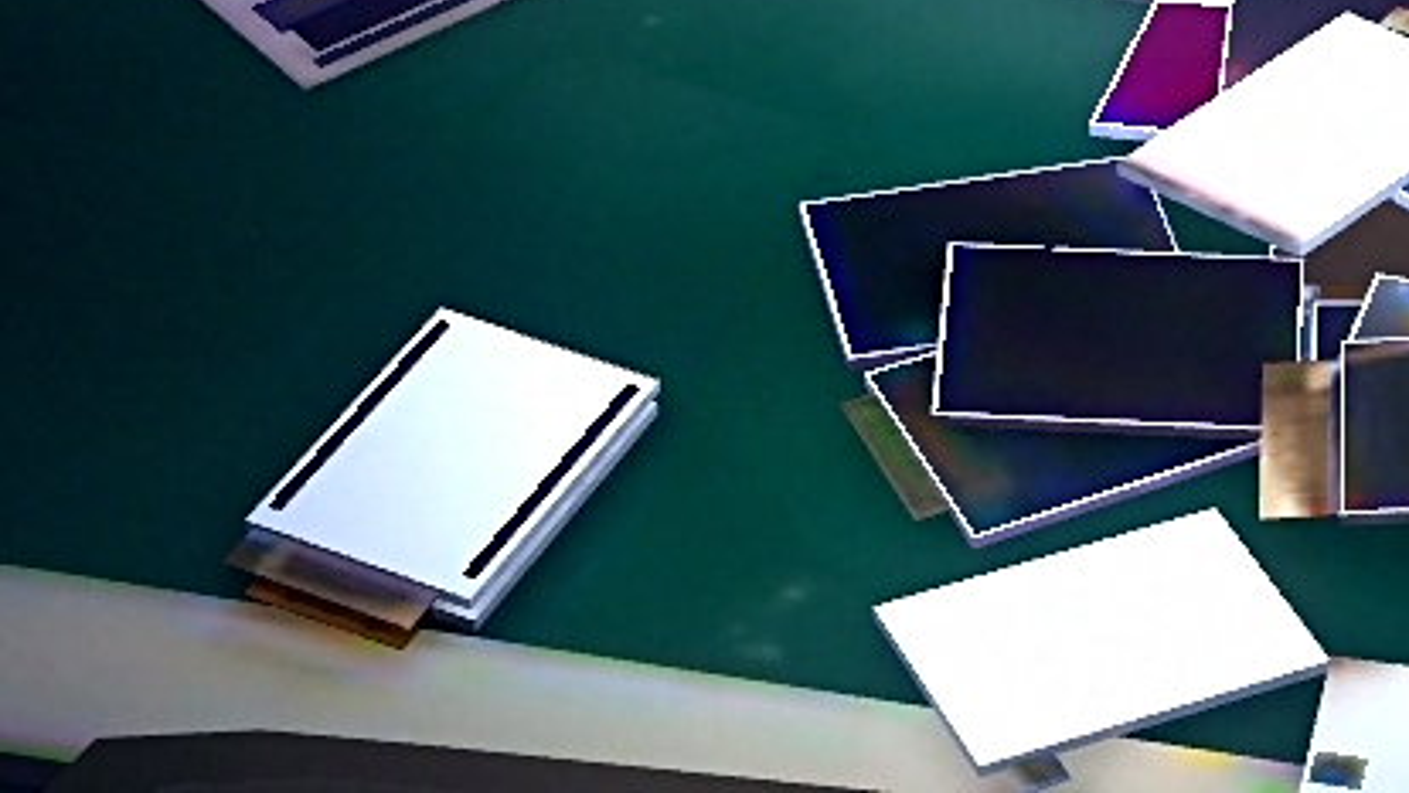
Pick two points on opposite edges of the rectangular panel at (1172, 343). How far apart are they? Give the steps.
True span ≈ 6.5 cm
Edge pixels: (939, 333), (1309, 350)
Apparent span = √((1309 − 939)² + (350 − 333)²) = 370 px
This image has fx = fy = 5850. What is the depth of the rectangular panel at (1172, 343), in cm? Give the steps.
Depth = focal length × true span ÷ apparent span = 5850 × 6.5 ÷ 370 = 102.8 cm
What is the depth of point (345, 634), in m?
0.97
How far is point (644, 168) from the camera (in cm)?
107.5
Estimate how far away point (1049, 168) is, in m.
1.07
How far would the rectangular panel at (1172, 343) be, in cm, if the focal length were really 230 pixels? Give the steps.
Depth = focal length × true span ÷ apparent span = 230 × 6.5 ÷ 370 = 4.0 cm
